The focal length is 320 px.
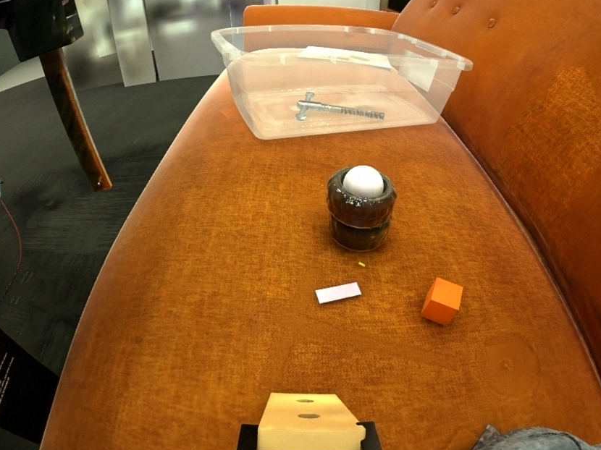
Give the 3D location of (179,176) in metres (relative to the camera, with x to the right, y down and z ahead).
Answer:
(-0.161, -0.063, 0.398)

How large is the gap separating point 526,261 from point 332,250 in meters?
0.235

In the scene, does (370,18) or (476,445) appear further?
(370,18)

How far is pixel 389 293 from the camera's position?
0.877 ft

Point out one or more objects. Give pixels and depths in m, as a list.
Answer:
- small white paper strip [327,296]: 0.259 m
- orange cube [434,310]: 0.236 m
- white egg-shaped ball [367,181]: 0.260 m
- black hollow ring [360,207]: 0.257 m
- clear plastic bin [384,86]: 0.409 m
- small wooden board [312,415]: 0.125 m

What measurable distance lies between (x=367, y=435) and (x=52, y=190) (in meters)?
1.545

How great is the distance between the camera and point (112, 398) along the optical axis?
187 mm

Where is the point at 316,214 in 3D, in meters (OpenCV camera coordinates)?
(0.017, -0.011, 0.337)

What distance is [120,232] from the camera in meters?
0.362

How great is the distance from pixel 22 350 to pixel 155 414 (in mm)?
149

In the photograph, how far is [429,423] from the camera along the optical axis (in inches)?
7.17

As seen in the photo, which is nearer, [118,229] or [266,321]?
[266,321]

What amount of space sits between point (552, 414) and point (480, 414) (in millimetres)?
76

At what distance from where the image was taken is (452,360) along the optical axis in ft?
0.718

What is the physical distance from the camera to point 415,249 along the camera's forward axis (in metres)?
0.306

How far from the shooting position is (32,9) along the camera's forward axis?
109mm

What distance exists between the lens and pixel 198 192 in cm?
36.1

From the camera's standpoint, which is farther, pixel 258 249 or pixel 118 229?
pixel 118 229
